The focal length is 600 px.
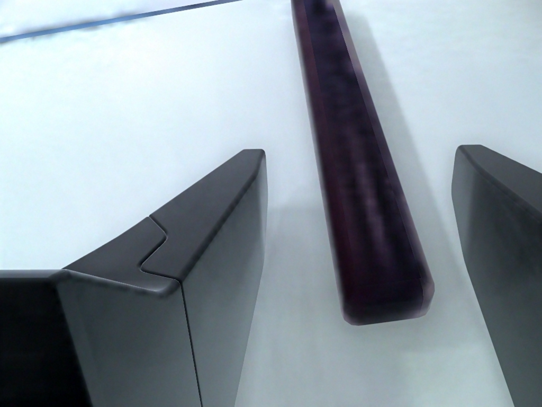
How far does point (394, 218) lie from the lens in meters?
0.10

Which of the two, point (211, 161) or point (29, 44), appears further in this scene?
point (29, 44)

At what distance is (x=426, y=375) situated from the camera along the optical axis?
9.5 centimetres

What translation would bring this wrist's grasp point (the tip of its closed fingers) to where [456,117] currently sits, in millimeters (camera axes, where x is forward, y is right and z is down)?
(16, 23, -13)

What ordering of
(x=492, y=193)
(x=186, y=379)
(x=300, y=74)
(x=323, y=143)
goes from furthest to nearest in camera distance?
(x=300, y=74) → (x=323, y=143) → (x=492, y=193) → (x=186, y=379)

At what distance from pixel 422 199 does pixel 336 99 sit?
2.6 cm

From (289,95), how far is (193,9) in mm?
43

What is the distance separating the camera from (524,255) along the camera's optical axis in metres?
0.08

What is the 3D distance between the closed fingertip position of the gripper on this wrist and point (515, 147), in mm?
35

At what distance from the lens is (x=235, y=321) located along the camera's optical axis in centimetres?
8.7

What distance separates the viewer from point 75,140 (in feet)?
0.43

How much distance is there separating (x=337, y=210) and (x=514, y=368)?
0.04 metres

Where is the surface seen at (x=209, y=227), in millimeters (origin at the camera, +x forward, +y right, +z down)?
(75, -8, 3)

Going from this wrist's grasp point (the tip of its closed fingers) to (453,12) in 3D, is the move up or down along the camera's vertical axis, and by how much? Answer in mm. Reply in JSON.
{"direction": "up", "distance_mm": 42}

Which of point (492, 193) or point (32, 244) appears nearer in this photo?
point (492, 193)

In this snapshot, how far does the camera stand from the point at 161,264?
6.6 cm

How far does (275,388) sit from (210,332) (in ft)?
0.09

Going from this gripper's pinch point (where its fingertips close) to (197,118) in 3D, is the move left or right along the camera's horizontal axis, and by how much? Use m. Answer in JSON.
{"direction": "left", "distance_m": 0.033}

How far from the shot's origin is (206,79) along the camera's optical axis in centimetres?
14.1

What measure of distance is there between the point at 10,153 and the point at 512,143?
107 millimetres

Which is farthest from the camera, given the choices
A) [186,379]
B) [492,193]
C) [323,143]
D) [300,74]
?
[300,74]

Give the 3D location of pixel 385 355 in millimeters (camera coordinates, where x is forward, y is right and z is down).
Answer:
(98, 19, 25)

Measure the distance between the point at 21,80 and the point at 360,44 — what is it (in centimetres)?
8.3

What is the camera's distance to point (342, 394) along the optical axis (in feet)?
0.31

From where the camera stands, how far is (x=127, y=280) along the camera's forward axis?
2.46 inches

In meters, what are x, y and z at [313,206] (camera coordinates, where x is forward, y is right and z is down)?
(0.117, 0.008, 0.001)
